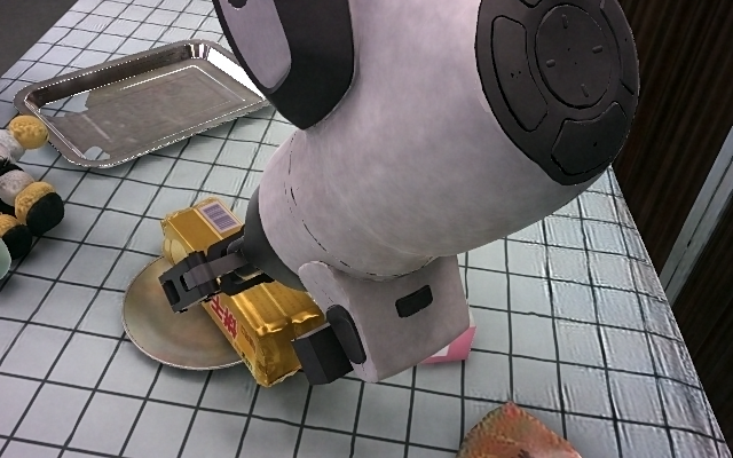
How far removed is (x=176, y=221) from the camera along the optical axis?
1.760 ft

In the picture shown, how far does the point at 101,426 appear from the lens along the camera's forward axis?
18.10 inches

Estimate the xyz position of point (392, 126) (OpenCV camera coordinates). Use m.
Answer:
(0.008, -0.033, 0.221)

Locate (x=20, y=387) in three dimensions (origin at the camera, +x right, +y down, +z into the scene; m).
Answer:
(-0.241, 0.110, 0.477)

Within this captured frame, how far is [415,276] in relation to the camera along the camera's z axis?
0.329 meters

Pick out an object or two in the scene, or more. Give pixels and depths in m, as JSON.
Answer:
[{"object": "tray", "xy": [198, 83], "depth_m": 0.798}]

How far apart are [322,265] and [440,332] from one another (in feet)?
0.241

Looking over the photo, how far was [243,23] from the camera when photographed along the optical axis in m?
0.256

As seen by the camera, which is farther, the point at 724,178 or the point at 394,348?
the point at 724,178

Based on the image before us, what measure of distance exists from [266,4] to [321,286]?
134 mm

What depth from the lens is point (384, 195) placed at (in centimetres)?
23.9

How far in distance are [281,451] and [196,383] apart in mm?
84

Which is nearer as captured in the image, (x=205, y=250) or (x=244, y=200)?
(x=205, y=250)

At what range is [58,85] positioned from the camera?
74.7cm

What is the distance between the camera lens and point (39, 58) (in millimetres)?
813

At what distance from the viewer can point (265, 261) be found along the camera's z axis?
36.9cm

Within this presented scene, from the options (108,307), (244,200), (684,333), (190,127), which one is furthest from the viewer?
(684,333)

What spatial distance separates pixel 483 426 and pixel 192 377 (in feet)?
0.685
